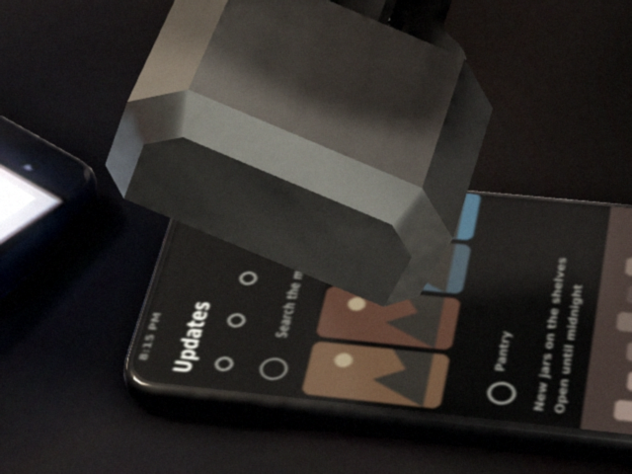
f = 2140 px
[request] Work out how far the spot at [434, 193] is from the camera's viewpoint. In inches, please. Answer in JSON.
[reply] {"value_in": 14.6}
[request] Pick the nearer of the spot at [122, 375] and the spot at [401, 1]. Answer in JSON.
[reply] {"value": "spot at [401, 1]"}
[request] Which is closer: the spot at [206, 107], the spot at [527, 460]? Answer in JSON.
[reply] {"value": "spot at [206, 107]"}
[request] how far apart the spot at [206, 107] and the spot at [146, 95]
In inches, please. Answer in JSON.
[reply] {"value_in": 0.5}
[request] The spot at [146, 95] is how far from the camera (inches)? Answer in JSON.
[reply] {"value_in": 14.6}
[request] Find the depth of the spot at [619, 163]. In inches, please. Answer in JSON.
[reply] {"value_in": 22.0}
